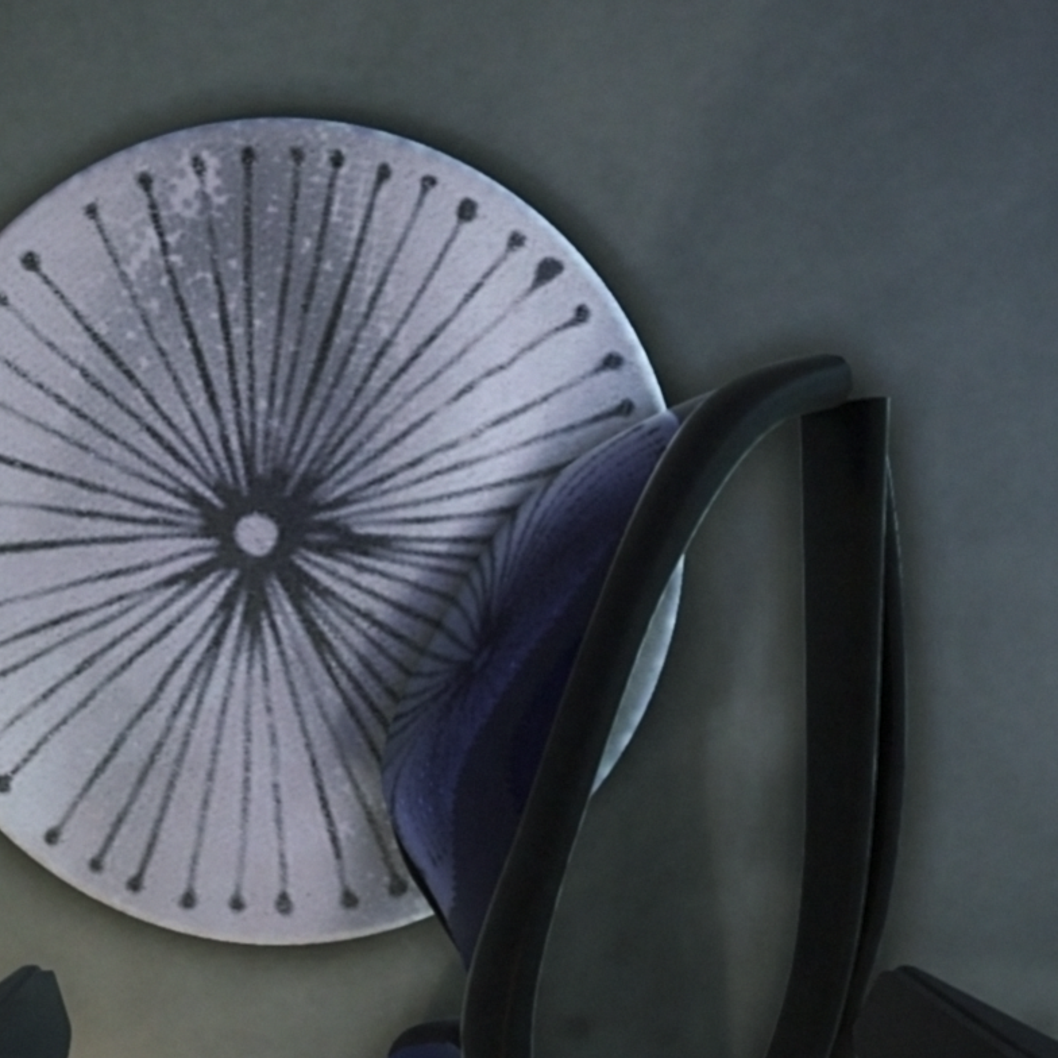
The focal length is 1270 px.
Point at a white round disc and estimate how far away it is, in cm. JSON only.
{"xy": [162, 548], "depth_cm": 16.2}
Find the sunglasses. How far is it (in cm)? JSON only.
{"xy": [459, 821], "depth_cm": 13.1}
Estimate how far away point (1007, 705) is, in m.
0.156
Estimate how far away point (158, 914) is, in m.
0.163
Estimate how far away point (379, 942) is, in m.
0.167
